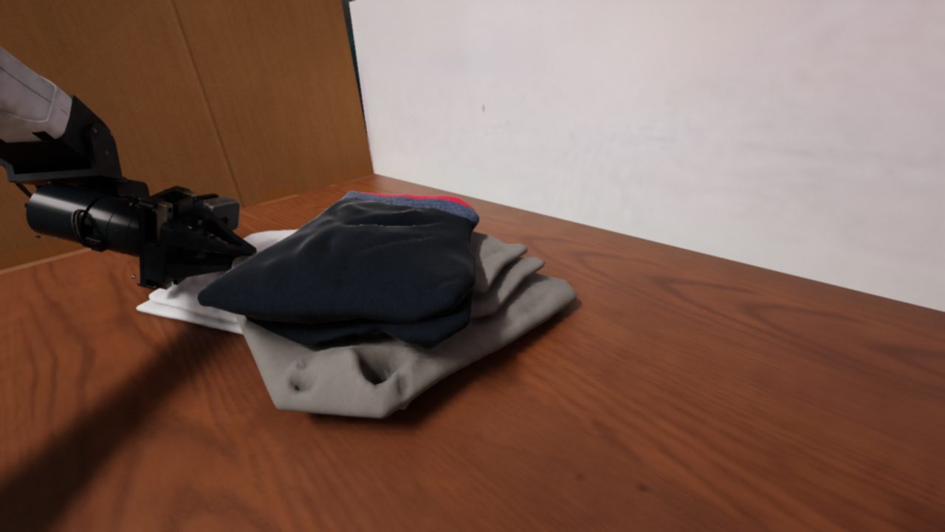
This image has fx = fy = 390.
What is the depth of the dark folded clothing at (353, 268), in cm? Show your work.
True span ≈ 19.6 cm
Opposite edges: (240, 263), (476, 275)
Span in the image = √((476 - 240)² + (275 - 263)²) = 236 px
Depth = focal length · true span / span in the image = 390 · 19.6 / 236 = 32.4 cm
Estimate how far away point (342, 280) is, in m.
0.292
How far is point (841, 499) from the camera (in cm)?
23.7
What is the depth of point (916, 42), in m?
0.350
